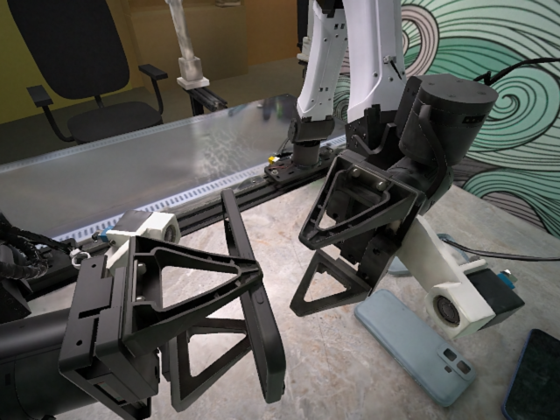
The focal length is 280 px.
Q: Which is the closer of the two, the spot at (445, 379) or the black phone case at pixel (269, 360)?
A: The black phone case at pixel (269, 360).
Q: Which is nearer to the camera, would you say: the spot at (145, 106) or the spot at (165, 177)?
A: The spot at (165, 177).
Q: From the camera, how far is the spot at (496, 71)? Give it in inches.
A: Approx. 23.3 inches.
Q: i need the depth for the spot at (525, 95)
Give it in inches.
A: Approx. 22.5 inches.
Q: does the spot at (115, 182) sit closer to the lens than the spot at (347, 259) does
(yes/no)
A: No.
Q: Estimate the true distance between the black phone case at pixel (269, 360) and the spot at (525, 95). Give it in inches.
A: Approx. 27.8 inches.
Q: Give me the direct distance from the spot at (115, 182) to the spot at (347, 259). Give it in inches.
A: Approx. 23.9 inches.
